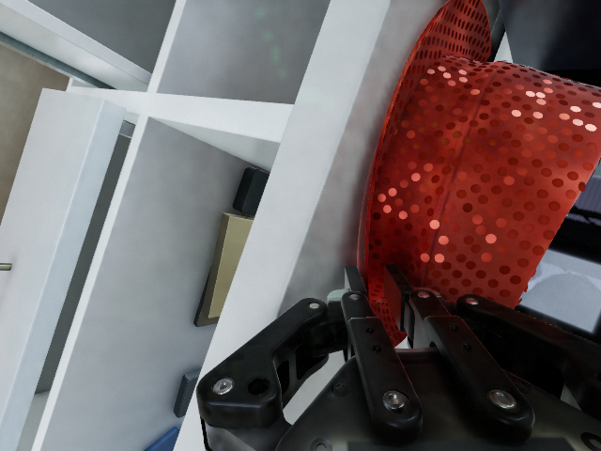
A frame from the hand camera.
Q: which one closer to camera, the spot at pixel 423,423 or the spot at pixel 353,294?
A: The spot at pixel 423,423, I think.
Q: What's the distance to the spot at pixel 412,11 from the camera position?
A: Approximately 13.2 cm.
Q: Estimate how far from the lens the spot at pixel 56,100 is.
A: It's about 34.3 cm away.
Q: Determine whether the spot at pixel 128,18 or the spot at pixel 235,294 is closer to the camera.
A: The spot at pixel 235,294 is closest.
Q: Say the depth of the spot at pixel 592,114.
A: Approximately 13.1 cm.
Q: Estimate, in the real 3D scene, the distance from the spot at pixel 353,294 to the spot at pixel 592,114.
A: Just about 15.7 cm.
